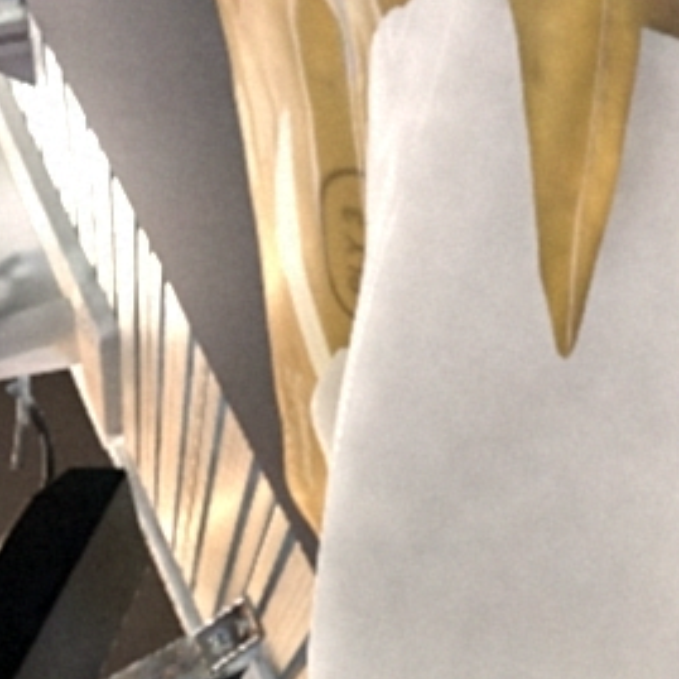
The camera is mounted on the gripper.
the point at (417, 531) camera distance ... 11.0 centimetres.
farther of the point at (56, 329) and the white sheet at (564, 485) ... The point at (56, 329).
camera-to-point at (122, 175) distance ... 48.6 centimetres.
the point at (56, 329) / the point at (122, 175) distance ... 25.1 centimetres.
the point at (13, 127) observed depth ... 72.0 centimetres.
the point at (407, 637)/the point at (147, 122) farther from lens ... The point at (147, 122).
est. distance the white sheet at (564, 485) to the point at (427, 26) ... 5.7 centimetres.
